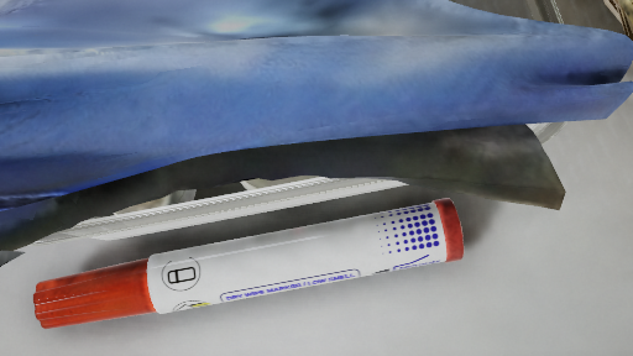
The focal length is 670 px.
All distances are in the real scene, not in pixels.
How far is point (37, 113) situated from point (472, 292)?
13.9 centimetres

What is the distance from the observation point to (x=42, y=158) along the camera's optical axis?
14.5cm

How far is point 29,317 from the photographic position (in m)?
0.222

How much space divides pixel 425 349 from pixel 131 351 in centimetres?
9.4

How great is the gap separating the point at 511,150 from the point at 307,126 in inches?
2.01

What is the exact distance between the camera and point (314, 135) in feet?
0.486

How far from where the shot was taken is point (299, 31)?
7.18 inches

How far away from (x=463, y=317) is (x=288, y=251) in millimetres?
59

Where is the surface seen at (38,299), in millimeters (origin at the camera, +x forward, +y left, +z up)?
(206, 85, -37)

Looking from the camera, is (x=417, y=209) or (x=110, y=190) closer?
(x=110, y=190)

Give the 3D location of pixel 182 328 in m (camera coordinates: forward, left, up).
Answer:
(0.217, 0.043, -0.049)

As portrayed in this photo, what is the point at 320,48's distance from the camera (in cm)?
15.5

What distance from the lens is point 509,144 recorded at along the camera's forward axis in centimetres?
16.3

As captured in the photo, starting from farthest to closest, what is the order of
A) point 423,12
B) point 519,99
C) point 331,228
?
point 331,228, point 423,12, point 519,99

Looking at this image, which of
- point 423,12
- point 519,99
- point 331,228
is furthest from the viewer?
point 331,228

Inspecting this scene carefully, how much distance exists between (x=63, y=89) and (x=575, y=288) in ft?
0.528

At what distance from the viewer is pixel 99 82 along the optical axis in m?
0.148

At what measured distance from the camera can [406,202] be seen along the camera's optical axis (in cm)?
22.7

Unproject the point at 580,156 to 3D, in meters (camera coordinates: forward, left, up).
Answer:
(0.229, -0.090, 0.007)

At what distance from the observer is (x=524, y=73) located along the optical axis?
0.545ft

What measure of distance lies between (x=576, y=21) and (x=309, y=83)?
14.6 centimetres

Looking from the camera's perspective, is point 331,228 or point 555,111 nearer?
point 555,111

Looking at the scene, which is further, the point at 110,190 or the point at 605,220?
the point at 605,220
